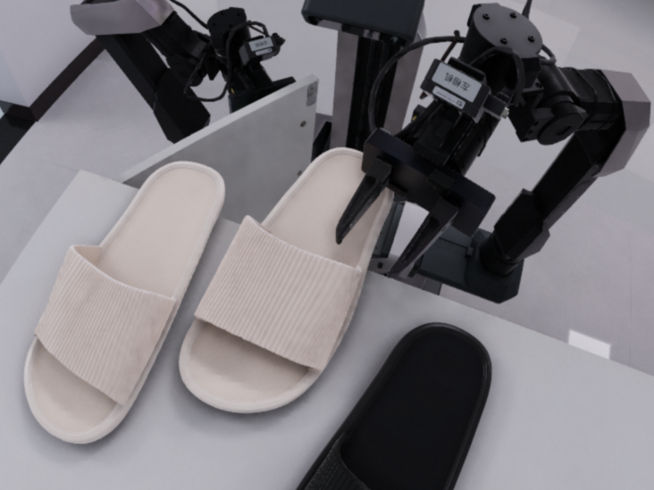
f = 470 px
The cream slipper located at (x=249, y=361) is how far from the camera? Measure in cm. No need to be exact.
32 cm
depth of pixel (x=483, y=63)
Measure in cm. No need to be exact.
32 cm
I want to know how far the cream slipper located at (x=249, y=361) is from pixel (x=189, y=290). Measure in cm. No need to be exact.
8 cm
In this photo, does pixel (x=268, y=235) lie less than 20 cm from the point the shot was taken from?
No
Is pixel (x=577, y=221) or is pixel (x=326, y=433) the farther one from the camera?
Pixel (x=577, y=221)
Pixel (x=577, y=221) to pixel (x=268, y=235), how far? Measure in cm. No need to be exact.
161 cm
